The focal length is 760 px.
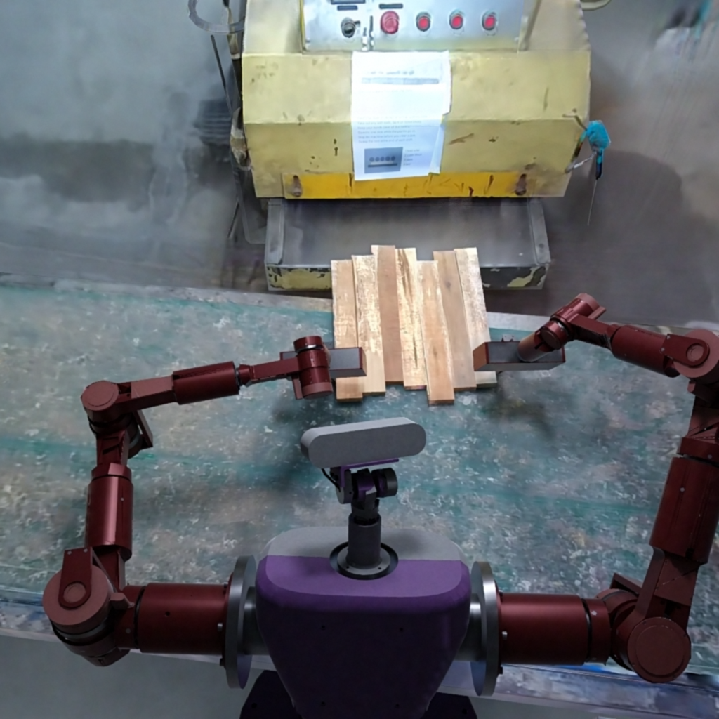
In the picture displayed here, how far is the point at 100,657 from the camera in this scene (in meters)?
1.062

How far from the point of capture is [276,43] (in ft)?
5.388

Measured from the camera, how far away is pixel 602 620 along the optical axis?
1.010 meters

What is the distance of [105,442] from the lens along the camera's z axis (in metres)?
1.296

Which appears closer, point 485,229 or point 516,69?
point 516,69

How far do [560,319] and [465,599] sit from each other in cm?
56.2

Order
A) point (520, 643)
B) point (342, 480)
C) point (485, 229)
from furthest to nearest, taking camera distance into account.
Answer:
point (485, 229) > point (520, 643) > point (342, 480)

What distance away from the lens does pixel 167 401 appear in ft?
4.239

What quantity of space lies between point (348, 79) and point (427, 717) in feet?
4.699

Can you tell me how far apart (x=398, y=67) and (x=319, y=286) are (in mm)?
534

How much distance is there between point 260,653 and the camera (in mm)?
1018

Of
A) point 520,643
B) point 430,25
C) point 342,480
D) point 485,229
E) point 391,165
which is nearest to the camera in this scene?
point 342,480

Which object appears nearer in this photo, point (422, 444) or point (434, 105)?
point (422, 444)

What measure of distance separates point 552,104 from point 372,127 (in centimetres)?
39.5

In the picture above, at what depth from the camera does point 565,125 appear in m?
1.651

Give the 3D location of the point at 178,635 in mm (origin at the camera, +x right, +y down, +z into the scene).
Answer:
(-239, 365, 1003)

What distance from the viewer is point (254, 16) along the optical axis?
5.534 feet

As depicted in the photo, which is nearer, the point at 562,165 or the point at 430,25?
the point at 430,25

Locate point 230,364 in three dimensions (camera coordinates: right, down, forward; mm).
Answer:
(-219, 8, 1290)

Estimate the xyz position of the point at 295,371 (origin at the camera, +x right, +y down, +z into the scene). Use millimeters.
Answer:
(-109, 20, 1298)

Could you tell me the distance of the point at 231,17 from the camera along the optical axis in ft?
6.131

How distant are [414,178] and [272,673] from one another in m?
1.207

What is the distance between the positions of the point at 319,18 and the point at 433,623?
1.239m
